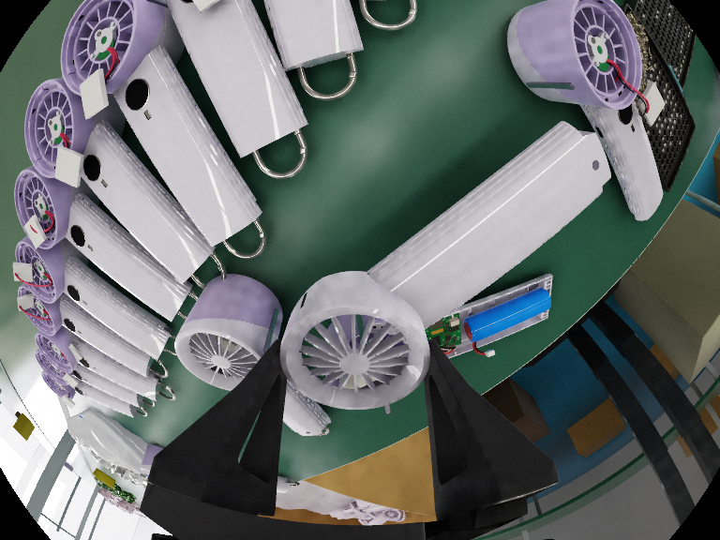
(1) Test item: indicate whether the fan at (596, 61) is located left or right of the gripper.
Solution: right
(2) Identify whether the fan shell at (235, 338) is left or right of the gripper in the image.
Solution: left
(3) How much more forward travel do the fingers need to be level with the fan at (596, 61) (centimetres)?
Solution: approx. 4.8 centimetres
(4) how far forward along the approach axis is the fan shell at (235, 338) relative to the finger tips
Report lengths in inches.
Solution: approx. 0.5 inches
